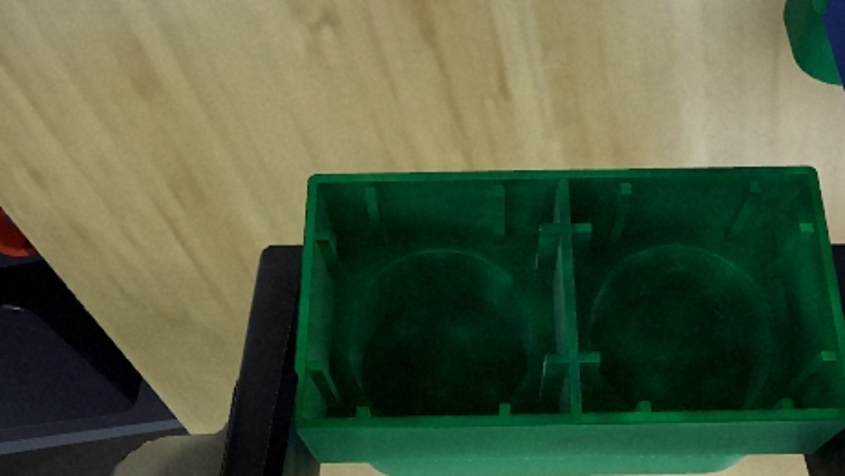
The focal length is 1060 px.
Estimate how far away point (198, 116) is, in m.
0.262
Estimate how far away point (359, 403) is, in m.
0.135
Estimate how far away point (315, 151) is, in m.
0.271
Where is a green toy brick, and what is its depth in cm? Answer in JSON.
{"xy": [469, 312], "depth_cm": 16.0}
